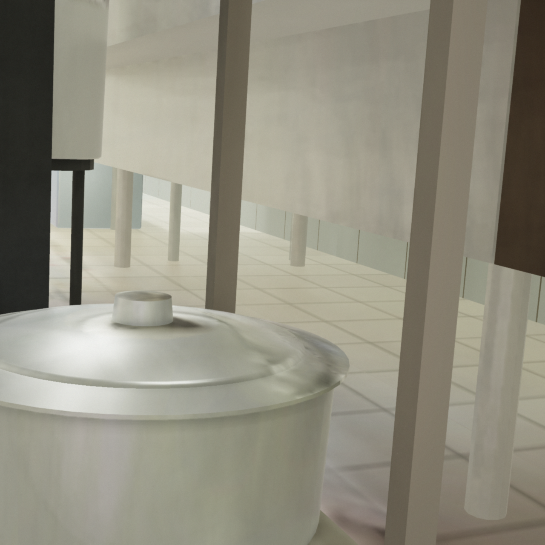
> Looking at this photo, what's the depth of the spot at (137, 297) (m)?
0.672 m
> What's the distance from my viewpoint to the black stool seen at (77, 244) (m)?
1.608 m
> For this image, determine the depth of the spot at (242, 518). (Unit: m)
0.584 m
